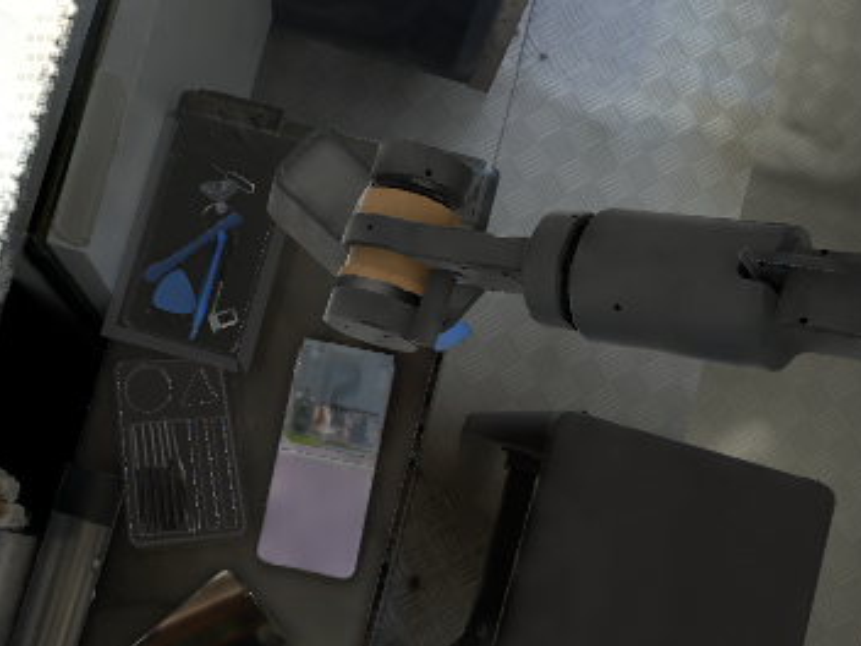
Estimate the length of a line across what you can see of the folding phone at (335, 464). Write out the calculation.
True size: about 7.3 cm
Edges: (276, 453), (373, 472)
Apparent size = sqrt((373 - 276)^2 + (472 - 453)^2) = 99 px
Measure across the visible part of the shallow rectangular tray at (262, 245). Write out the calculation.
True size: about 11.3 cm
Edges: (134, 221), (278, 260)
Apparent size = sqrt((278 - 134)^2 + (260 - 221)^2) = 149 px
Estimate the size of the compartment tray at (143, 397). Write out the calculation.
True size: about 13.6 cm
Edges: (171, 359), (189, 543)
Apparent size = sqrt((189 - 171)^2 + (543 - 359)^2) = 185 px
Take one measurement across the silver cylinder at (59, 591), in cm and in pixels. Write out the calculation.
True size: about 4.7 cm
Edges: (29, 582), (92, 601)
Apparent size = sqrt((92 - 29)^2 + (601 - 582)^2) = 66 px
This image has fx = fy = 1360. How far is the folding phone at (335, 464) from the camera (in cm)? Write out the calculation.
Distance = focal length * true size / apparent size = 1360 * 7.3 / 99 = 100.3 cm
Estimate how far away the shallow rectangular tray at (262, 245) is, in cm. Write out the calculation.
Distance = focal length * true size / apparent size = 1360 * 11.3 / 149 = 103.1 cm
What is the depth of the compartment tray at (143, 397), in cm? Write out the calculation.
Distance = focal length * true size / apparent size = 1360 * 13.6 / 185 = 100.0 cm
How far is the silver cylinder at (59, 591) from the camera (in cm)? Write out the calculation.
Distance = focal length * true size / apparent size = 1360 * 4.7 / 66 = 96.8 cm
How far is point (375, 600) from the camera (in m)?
1.033
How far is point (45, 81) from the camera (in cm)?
80.6
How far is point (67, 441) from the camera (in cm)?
121.7
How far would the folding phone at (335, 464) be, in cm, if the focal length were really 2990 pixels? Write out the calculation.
Distance = focal length * true size / apparent size = 2990 * 7.3 / 99 = 220.5 cm
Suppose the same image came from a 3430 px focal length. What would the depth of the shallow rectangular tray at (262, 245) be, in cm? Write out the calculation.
Distance = focal length * true size / apparent size = 3430 * 11.3 / 149 = 260.1 cm
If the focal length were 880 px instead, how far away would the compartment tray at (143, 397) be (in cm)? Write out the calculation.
Distance = focal length * true size / apparent size = 880 * 13.6 / 185 = 64.7 cm
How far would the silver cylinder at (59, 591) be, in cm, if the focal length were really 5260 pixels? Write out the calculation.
Distance = focal length * true size / apparent size = 5260 * 4.7 / 66 = 374.6 cm
